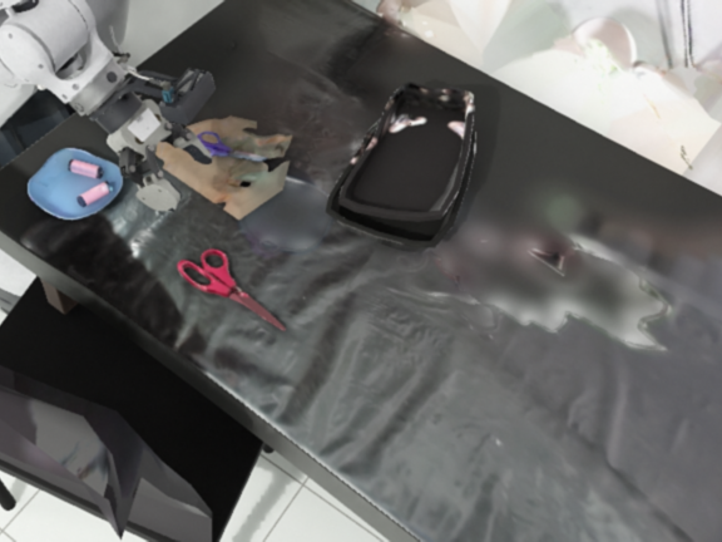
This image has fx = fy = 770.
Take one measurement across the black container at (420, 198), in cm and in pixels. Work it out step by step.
Actual size ≈ 18.3 cm
Edges: (366, 135), (464, 194)
Size in pixels = √((464 − 366)² + (194 − 135)²) = 114 px
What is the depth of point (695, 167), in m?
1.239
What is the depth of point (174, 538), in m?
1.184
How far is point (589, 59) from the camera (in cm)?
122.7
